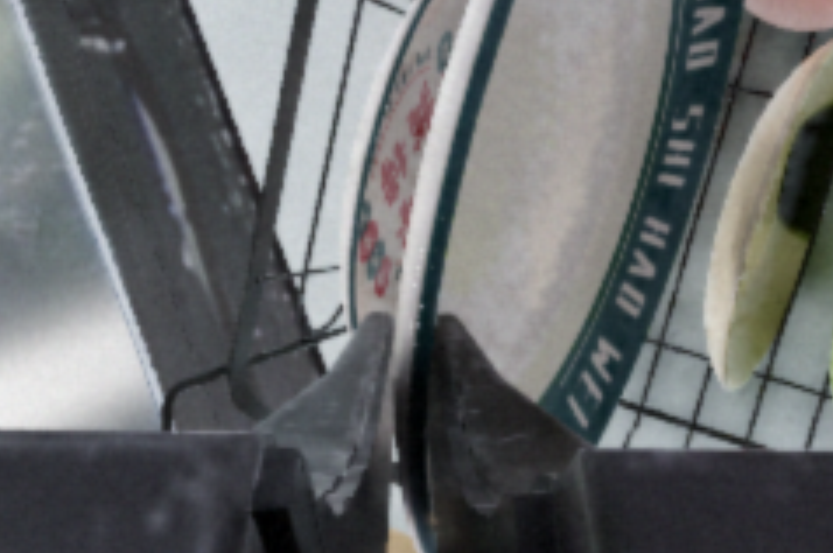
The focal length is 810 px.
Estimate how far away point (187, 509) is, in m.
0.034
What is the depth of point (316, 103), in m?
0.501
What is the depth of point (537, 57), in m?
0.172
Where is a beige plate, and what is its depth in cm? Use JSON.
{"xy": [747, 288], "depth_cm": 38.4}
